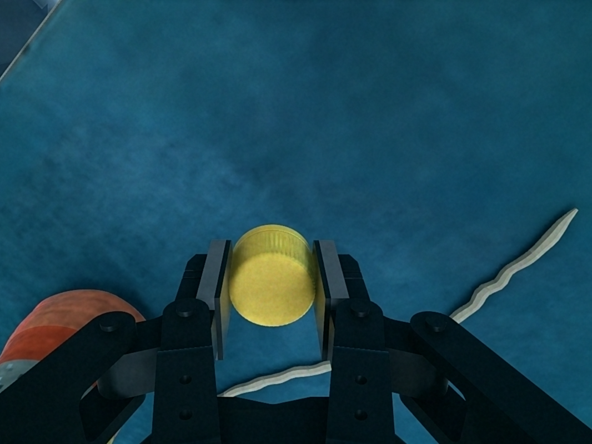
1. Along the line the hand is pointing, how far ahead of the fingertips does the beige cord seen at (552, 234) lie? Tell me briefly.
That'd be 3.8 cm.
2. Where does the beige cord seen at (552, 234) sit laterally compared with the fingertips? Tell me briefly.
Around 11.6 cm right.
